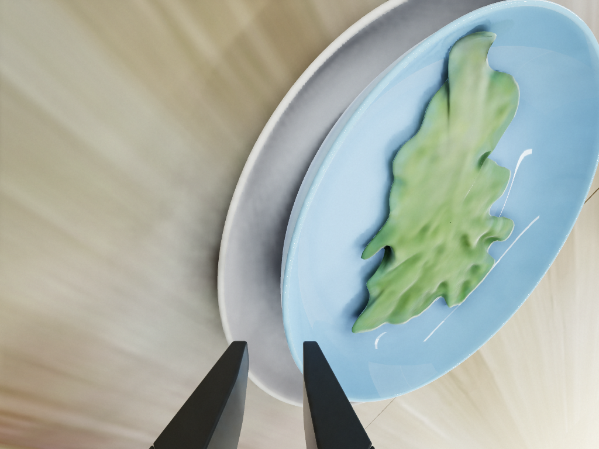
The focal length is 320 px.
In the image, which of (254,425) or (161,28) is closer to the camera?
(161,28)

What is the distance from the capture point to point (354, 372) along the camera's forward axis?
0.17m

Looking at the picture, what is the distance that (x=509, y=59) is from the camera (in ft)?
0.47

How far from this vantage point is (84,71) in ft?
0.30

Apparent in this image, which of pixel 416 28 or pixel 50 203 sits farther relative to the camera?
pixel 416 28

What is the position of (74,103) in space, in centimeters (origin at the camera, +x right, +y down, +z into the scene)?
(-6.7, -3.6, 9.4)

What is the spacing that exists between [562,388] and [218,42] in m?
0.74

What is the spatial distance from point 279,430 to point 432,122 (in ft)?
0.69

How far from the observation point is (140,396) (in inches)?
5.88

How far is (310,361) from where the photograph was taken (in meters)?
0.08

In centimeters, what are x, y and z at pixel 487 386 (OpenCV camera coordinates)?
(21.8, 18.8, 36.7)

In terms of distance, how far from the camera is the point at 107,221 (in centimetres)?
11.1

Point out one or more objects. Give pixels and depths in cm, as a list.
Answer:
- green lettuce (446, 211): 16.4 cm

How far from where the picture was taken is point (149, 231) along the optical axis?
11.9cm

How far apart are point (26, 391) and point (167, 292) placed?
2.51 inches

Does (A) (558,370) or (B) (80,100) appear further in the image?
(A) (558,370)

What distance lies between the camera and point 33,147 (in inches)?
3.70
